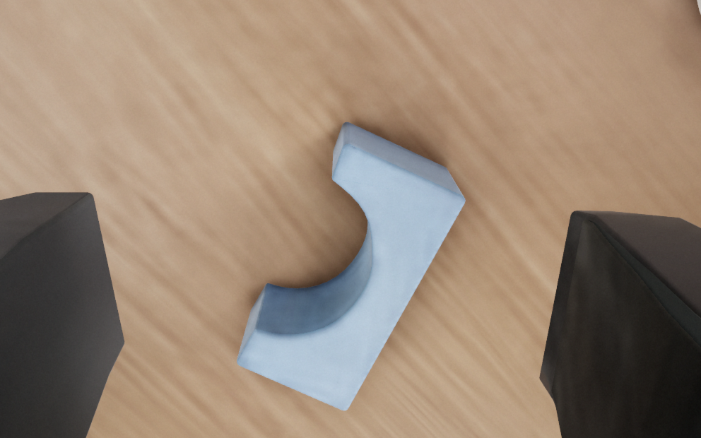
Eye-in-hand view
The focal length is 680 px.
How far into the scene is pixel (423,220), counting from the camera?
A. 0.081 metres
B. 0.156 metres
B
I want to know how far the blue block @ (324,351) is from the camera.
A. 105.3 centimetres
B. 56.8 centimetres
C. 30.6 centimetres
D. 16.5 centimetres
D
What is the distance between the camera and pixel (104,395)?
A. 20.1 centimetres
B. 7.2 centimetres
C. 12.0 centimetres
A
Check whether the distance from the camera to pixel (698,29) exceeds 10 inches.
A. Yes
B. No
B
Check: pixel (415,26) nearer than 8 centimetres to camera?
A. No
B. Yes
A
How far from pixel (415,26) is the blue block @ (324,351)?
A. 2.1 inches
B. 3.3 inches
B
